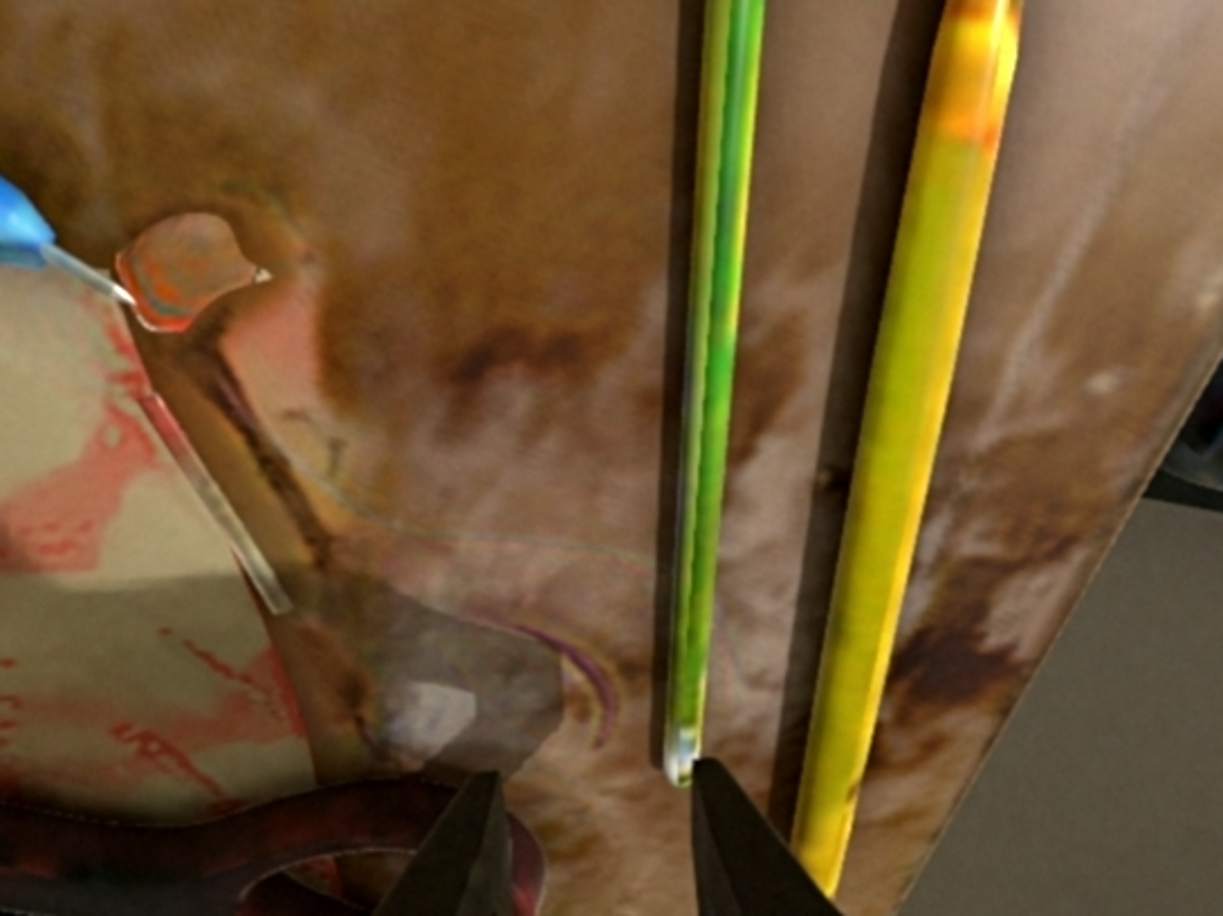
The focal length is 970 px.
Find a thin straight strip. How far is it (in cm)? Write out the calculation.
Location: (180, 445)
Edge pixels: (146, 395), (287, 612)
Size in pixels = sqrt((287 - 146)**2 + (612 - 395)**2) = 259 px
Real size ~ 3.2 cm
Distance = focal length * real size / size in pixels = 970 * 3.2 / 259 = 12.0 cm
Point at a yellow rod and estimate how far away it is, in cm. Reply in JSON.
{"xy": [914, 360], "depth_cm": 10.3}
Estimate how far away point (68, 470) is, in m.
0.114
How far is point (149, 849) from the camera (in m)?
0.144
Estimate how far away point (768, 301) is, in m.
0.108
